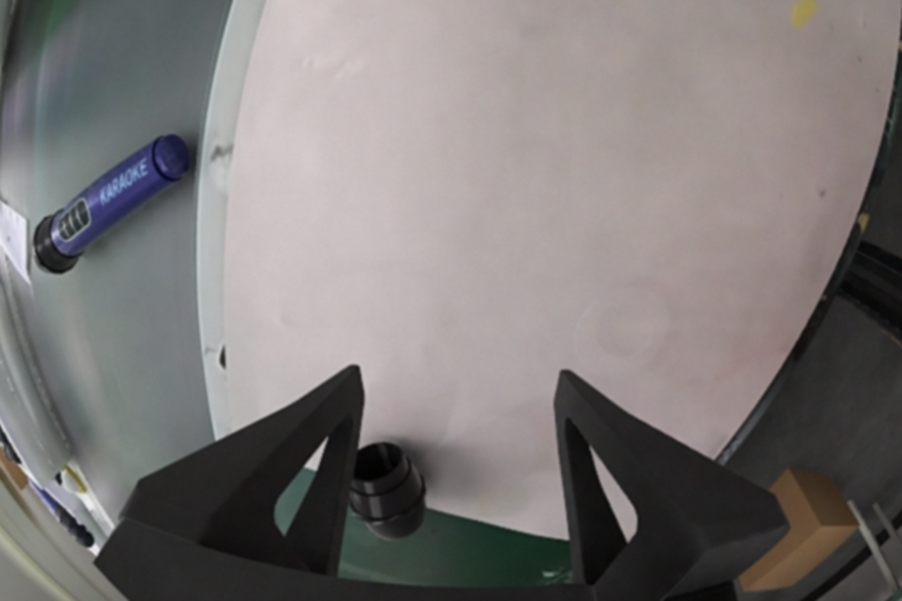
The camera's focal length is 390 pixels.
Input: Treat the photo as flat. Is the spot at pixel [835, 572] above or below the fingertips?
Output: below
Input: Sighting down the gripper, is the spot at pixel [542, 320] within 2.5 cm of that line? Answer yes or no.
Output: no
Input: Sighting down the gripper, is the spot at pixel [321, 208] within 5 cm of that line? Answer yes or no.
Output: no
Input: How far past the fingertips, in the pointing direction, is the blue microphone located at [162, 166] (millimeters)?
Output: 90 mm
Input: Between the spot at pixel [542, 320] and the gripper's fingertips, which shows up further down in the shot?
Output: the gripper's fingertips
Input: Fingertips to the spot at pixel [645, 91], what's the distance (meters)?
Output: 0.147 m
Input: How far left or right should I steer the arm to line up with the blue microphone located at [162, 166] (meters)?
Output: 0.167 m left
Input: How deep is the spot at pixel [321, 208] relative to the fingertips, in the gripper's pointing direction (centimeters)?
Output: 9.2 cm
